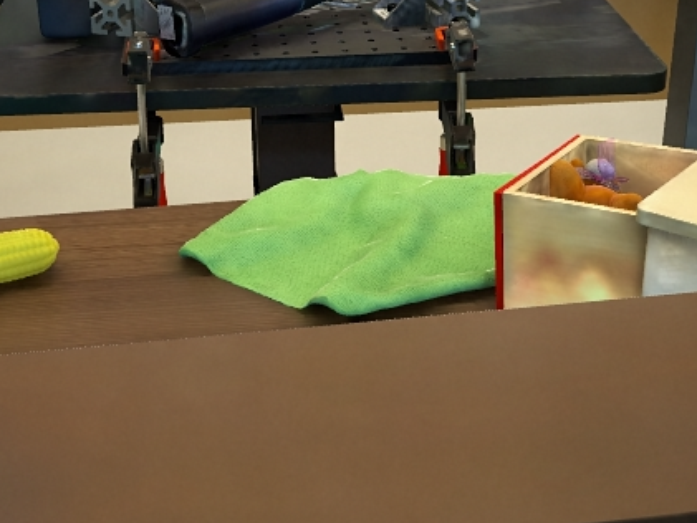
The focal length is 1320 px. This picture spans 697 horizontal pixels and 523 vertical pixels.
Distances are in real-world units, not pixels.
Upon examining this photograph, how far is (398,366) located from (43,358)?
151 millimetres

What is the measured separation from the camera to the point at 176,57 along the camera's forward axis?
1.113m

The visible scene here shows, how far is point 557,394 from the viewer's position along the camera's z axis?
540mm

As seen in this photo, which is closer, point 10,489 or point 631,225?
point 10,489

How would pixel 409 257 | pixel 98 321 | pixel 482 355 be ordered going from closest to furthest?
1. pixel 482 355
2. pixel 98 321
3. pixel 409 257

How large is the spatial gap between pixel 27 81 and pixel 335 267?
1.197 ft

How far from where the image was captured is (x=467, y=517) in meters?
0.474

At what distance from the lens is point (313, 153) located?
120.9 centimetres

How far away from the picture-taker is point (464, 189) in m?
0.988

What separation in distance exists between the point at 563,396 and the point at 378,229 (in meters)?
0.412

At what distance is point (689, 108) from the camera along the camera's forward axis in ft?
5.456

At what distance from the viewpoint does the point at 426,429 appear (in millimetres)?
519

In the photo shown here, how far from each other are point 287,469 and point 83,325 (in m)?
0.368

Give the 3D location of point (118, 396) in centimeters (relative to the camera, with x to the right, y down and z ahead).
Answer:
(-9.4, 5.5, 53.8)

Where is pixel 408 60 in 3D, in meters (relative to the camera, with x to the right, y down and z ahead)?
(0.051, -0.172, 1.125)

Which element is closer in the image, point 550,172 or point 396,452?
point 396,452

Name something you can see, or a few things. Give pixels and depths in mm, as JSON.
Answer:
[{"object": "green cloth", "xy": [293, 229], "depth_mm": 928}]

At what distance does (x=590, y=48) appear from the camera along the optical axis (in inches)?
45.80
